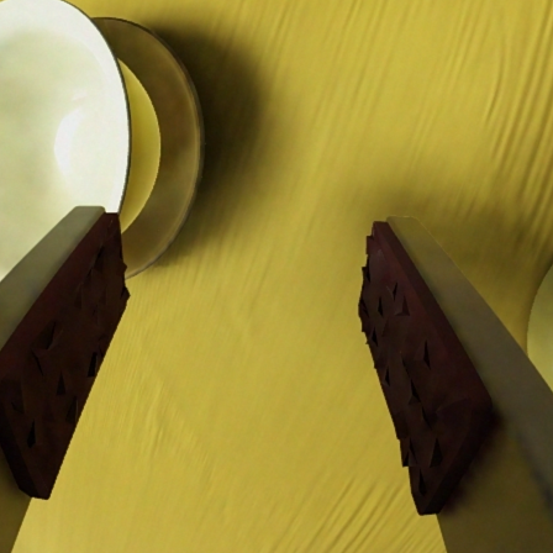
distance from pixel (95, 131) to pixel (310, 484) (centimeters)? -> It's about 16.1 centimeters.
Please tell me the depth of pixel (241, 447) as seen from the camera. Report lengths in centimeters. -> Estimated at 18.1 centimeters.
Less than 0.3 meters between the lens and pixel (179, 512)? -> yes
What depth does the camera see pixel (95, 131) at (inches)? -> Looks like 6.1 inches.
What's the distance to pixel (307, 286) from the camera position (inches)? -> I'd estimate 6.3 inches.
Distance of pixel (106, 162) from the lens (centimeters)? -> The camera is 15.6 centimeters from pixel (106, 162).
